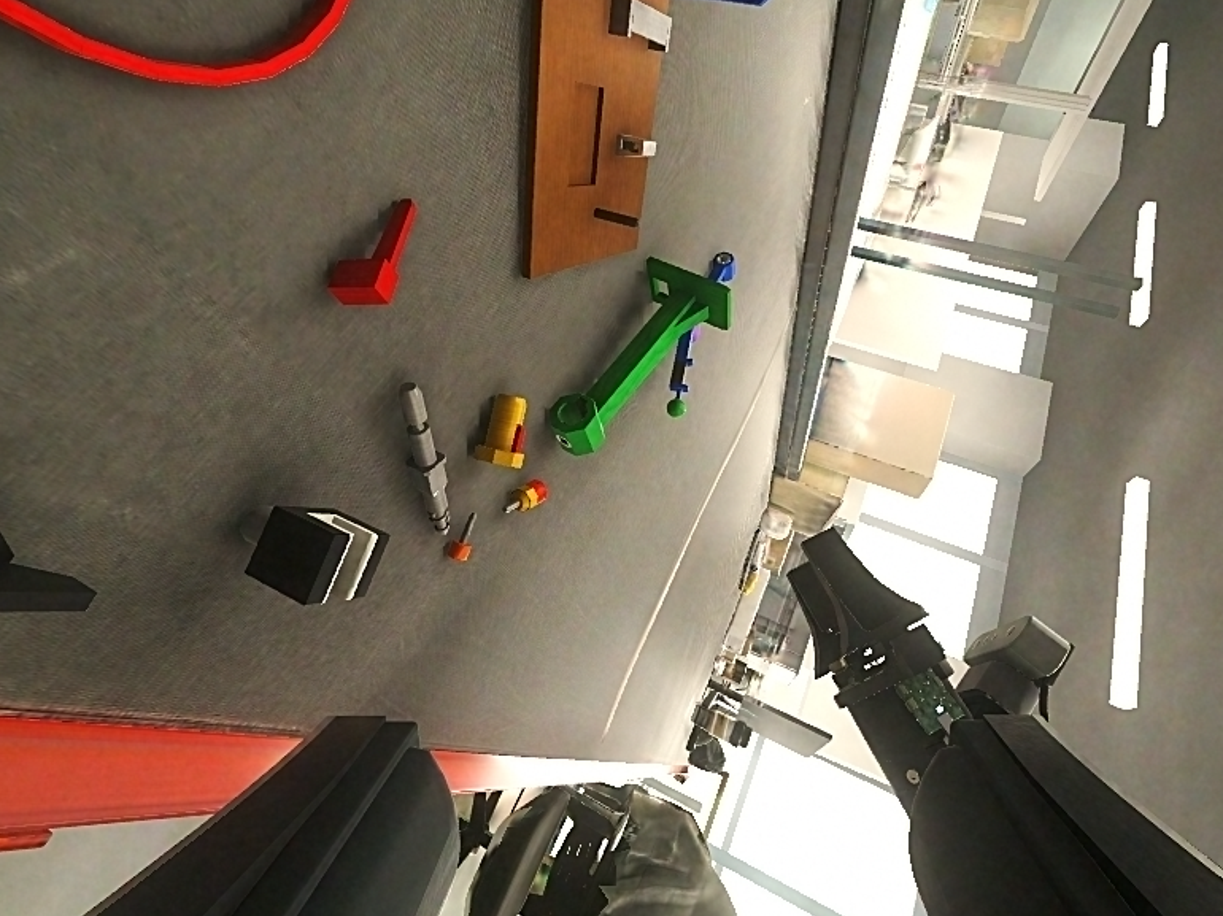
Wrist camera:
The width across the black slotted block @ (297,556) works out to 3.6 cm.
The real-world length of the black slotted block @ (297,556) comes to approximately 5.1 cm.
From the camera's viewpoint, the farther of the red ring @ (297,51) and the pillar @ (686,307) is the pillar.
